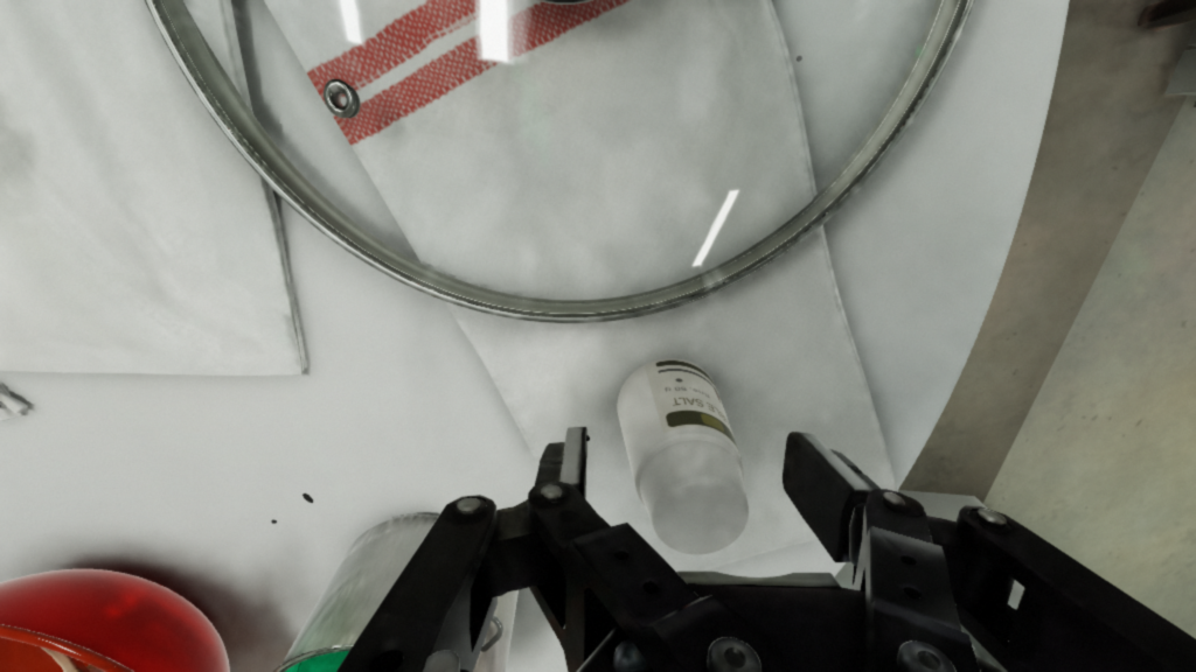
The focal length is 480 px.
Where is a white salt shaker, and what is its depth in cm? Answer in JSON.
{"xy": [690, 412], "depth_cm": 16.1}
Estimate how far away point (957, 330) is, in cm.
20.0
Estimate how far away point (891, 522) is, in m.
0.11
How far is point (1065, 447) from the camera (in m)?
1.08
